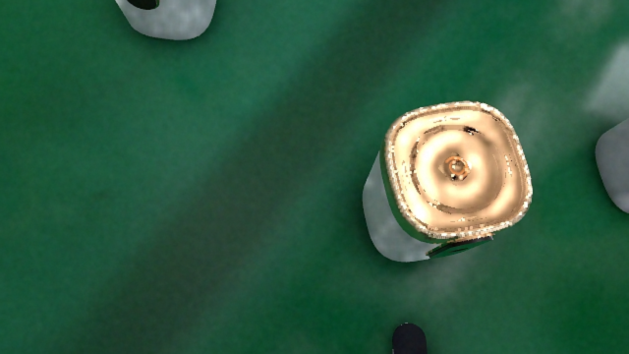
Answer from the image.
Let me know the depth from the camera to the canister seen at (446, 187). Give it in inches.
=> The depth is 6.3 inches.
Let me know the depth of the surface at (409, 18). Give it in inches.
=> The depth is 10.4 inches.
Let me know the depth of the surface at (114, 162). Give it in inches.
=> The depth is 9.4 inches.
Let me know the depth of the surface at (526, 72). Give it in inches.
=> The depth is 10.1 inches.
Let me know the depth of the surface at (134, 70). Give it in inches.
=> The depth is 10.0 inches.
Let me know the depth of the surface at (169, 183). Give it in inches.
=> The depth is 9.2 inches.
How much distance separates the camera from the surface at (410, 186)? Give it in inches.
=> Close to 6.3 inches.
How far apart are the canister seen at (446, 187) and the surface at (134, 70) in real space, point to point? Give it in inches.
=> Straight line: 7.2 inches.
